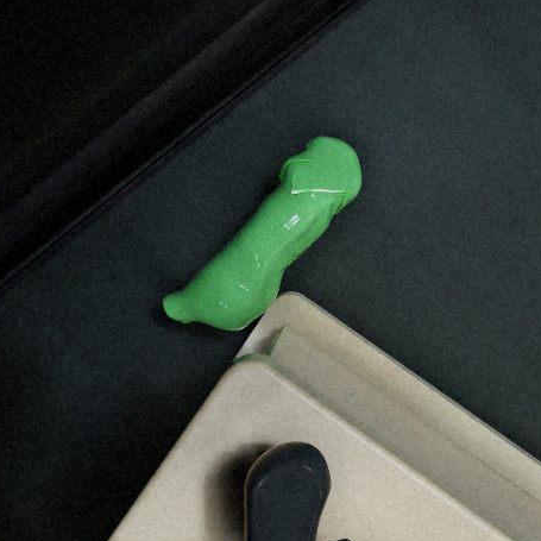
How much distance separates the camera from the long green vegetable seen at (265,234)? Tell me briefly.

Maybe 223mm.

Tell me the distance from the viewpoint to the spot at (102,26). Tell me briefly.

That's 179mm.

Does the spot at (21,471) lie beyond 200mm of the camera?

yes

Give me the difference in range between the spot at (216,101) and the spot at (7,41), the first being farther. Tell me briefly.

Roughly 77mm.

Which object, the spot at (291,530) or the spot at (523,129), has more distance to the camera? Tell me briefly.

The spot at (523,129).

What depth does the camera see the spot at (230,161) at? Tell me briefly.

Close to 252mm.

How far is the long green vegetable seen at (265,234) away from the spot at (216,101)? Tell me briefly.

approx 54mm

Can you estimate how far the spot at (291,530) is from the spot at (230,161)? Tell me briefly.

Just about 160mm.

